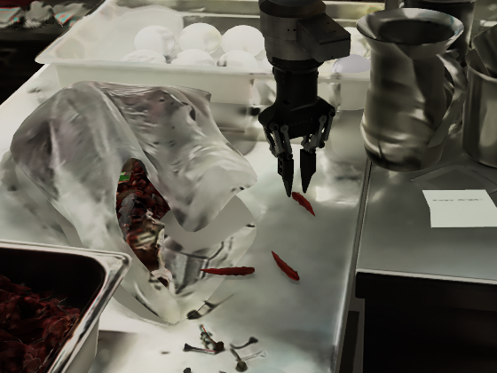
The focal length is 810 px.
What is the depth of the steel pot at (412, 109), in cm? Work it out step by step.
Real span ≈ 22.2 cm
Edge pixels: (410, 8), (417, 171)
Span in pixels = √((417 − 410)² + (171 − 8)²) = 163 px
Depth = focal length × real span / span in pixels = 810 × 22.2 / 163 = 110.3 cm
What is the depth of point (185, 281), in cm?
90.5
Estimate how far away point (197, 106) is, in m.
1.04
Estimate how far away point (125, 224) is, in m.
0.96
